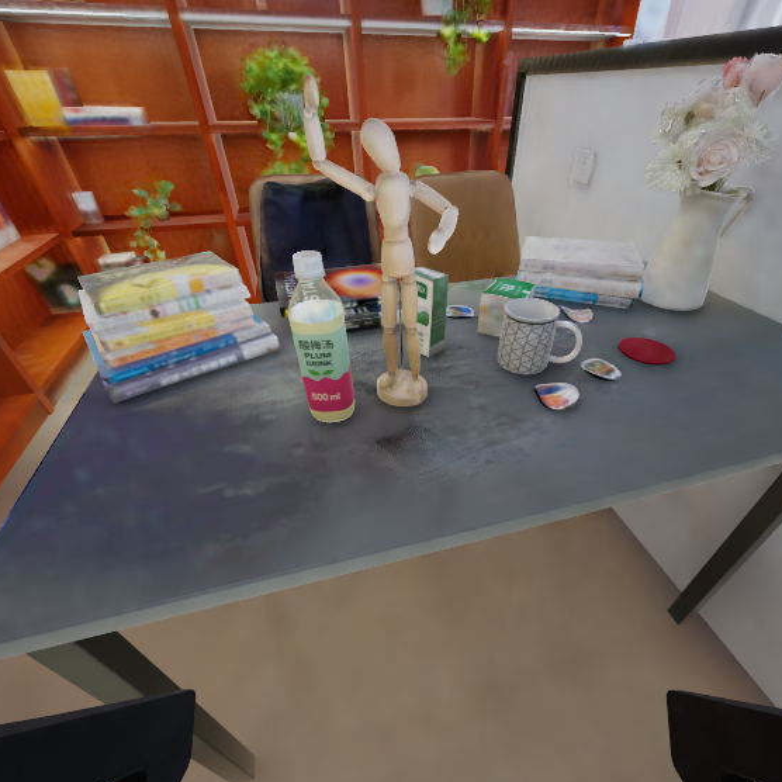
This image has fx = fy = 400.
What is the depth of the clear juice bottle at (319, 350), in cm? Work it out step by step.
Actual size ≈ 5.7 cm
Edge pixels: (296, 353), (347, 347)
Size in pixels = √((347 - 296)² + (353 - 347)²) = 51 px
Distance from the camera = focal length · actual size / size in pixels = 400 · 5.7 / 51 = 44.7 cm
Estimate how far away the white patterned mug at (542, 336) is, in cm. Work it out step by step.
Actual size ≈ 11.5 cm
Edge pixels: (500, 336), (581, 336)
Size in pixels = 581 - 500 = 81 px
Distance from the camera = focal length · actual size / size in pixels = 400 · 11.5 / 81 = 56.8 cm
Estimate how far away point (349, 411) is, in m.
0.514
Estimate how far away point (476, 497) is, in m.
0.423
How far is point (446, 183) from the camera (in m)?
1.288
